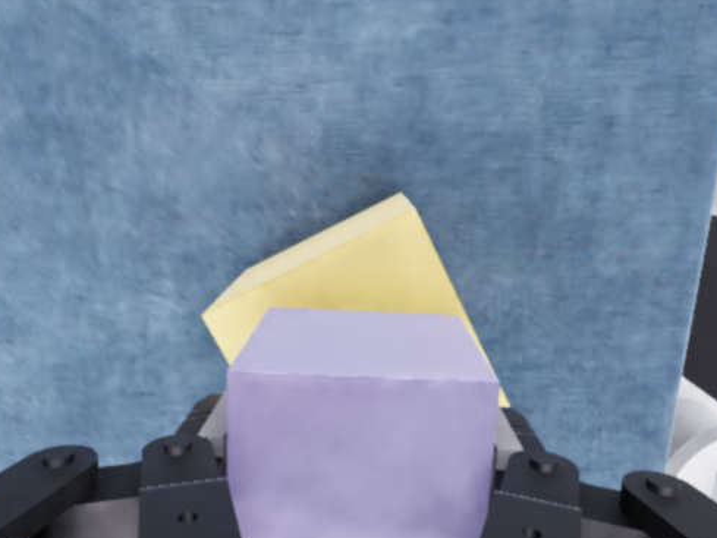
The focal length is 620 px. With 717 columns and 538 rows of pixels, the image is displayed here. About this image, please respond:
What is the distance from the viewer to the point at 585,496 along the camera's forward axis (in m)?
0.107

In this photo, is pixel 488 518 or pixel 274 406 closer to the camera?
pixel 488 518

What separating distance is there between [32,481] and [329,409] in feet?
0.161

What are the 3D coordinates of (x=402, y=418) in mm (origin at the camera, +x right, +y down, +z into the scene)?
(8, 27, 112)

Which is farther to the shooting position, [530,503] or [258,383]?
[258,383]

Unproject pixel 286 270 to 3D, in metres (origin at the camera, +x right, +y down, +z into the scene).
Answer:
(-0.021, 0.001, 0.180)

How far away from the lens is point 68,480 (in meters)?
0.096

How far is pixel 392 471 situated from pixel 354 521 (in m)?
0.013

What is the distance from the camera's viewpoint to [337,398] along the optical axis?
11.1 centimetres

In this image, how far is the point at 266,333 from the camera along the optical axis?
135mm

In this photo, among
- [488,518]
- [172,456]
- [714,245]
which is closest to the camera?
[488,518]

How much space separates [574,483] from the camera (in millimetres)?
101

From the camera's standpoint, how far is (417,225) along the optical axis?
0.173 m

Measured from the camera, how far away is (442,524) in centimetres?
11.6

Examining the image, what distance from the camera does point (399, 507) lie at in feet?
0.378

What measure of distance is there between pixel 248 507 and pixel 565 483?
5.8 centimetres

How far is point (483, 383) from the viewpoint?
11.1cm

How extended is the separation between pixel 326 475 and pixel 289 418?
13 millimetres

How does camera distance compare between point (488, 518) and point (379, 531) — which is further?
point (379, 531)

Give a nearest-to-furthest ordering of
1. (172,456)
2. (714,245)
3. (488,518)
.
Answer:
1. (488,518)
2. (172,456)
3. (714,245)

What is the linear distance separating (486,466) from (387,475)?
18 millimetres

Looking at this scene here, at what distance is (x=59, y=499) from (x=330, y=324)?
68 mm

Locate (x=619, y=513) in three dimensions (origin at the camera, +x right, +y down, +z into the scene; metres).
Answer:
(0.044, 0.041, 0.102)
